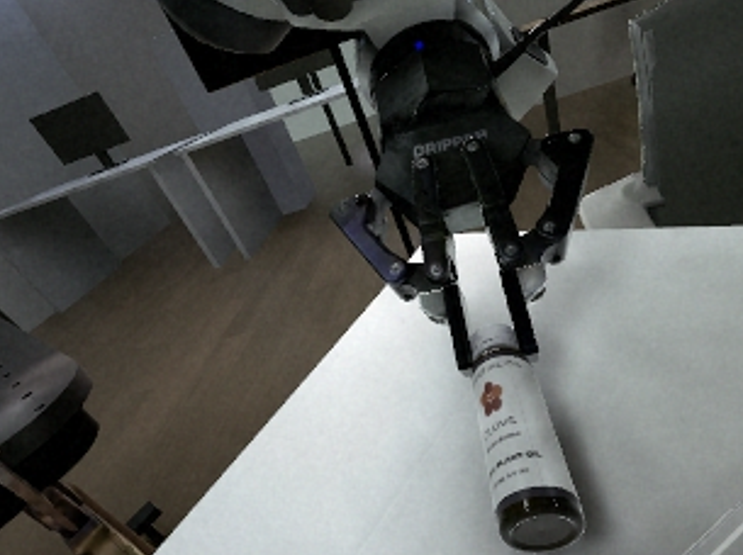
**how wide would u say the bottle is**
2.3 cm

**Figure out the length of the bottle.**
7.8 cm

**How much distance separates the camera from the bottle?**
13.5 cm

